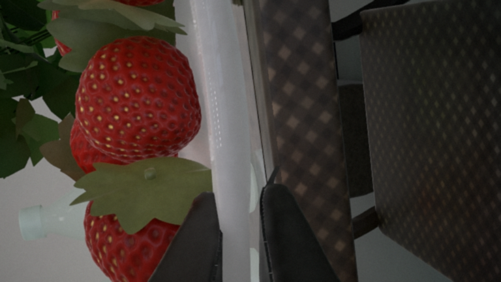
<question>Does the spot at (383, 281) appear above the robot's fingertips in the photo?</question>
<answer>No</answer>
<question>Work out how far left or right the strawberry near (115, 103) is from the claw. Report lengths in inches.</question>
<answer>1.2 inches left</answer>
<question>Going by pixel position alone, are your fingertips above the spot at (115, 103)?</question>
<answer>No</answer>
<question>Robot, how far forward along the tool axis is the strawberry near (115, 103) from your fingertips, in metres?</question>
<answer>Approx. 0.041 metres</answer>
